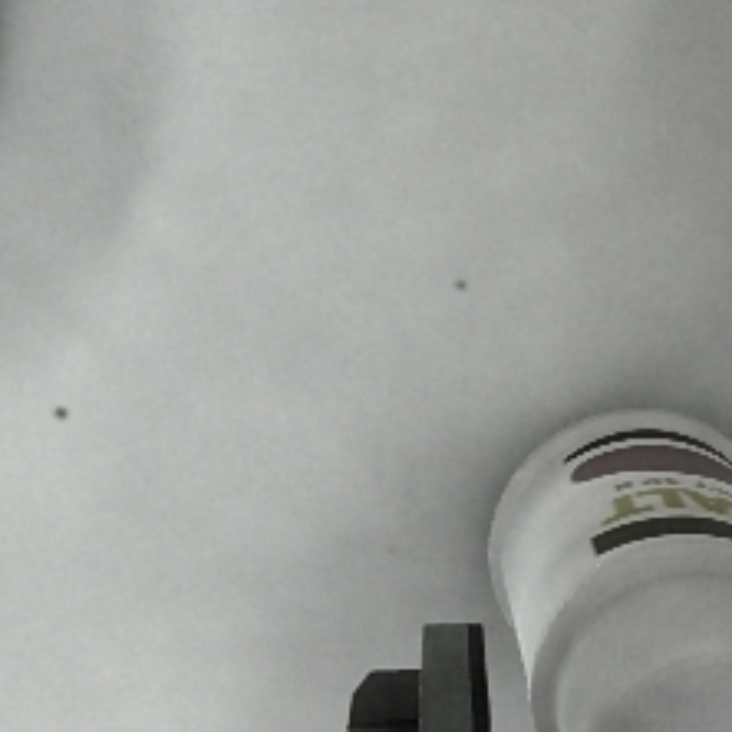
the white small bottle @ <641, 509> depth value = 19.7 cm.
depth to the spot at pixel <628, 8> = 21.7 cm.
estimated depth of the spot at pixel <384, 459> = 23.4 cm.
